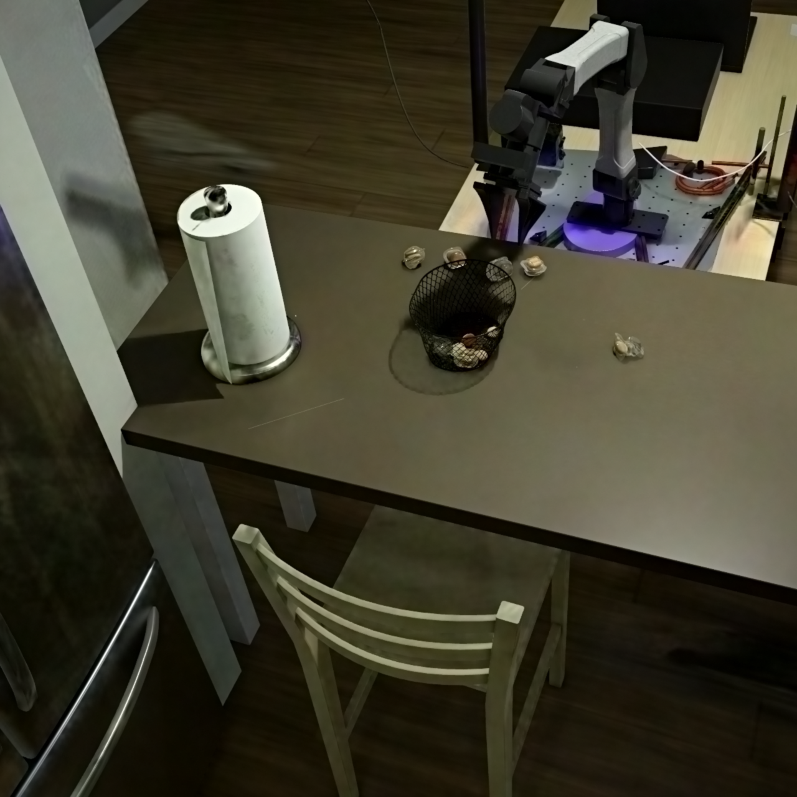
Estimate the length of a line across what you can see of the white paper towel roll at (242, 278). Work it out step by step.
Real size ≈ 13.5 cm
Edge pixels: (198, 292), (276, 269)
Apparent size = sqrt((276 - 198)^2 + (292 - 269)^2) = 81 px
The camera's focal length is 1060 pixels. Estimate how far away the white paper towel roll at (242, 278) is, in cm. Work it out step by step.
Depth = focal length * real size / apparent size = 1060 * 13.5 / 81 = 176.7 cm
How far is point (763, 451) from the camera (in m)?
1.639
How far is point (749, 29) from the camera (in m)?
2.710
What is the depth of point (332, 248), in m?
2.086
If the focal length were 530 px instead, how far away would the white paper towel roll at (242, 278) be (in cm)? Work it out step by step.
Depth = focal length * real size / apparent size = 530 * 13.5 / 81 = 88.3 cm
